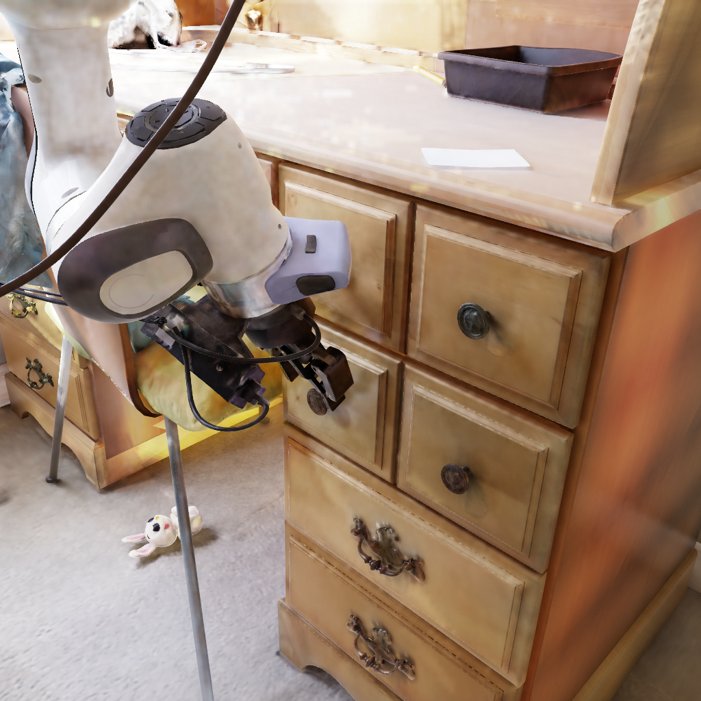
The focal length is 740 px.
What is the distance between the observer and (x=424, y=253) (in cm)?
65.3

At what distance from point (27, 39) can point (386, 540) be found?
1.907 ft

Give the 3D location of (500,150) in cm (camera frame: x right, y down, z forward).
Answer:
(13.4, -18.0, 66.8)

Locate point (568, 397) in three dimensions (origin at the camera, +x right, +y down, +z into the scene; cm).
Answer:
(17.6, 3.8, 60.1)

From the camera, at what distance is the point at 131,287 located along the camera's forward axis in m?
0.542

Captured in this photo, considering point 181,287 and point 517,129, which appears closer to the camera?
point 181,287

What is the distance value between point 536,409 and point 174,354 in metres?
0.312

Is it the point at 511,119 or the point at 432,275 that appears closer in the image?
the point at 432,275

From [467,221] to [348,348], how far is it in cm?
21.2

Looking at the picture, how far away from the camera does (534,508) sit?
66.0 centimetres

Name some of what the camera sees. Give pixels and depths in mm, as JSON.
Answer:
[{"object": "black tray", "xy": [526, 69], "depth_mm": 820}, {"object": "wooden desk drawer", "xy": [482, 276], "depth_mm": 614}, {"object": "small white card", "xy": [507, 154], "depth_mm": 654}, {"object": "white toy rabbit", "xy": [163, 533], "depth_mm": 1258}, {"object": "white clothes hanger", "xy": [250, 66], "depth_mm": 1105}]

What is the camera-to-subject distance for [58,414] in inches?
49.83

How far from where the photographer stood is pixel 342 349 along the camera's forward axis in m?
0.776

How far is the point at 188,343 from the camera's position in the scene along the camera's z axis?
61.9 centimetres

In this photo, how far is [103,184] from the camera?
531 mm

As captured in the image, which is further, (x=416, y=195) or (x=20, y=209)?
(x=20, y=209)

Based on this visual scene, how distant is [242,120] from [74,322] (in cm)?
35.2

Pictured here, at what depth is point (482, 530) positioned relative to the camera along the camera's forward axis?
0.716 m
